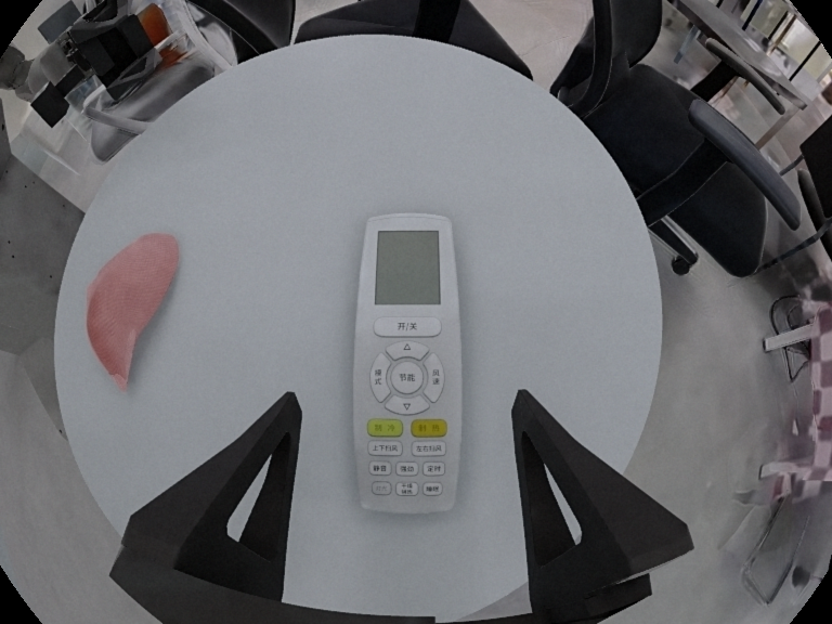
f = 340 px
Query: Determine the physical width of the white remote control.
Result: 0.05 m.
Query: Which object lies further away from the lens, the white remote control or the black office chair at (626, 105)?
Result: The black office chair.
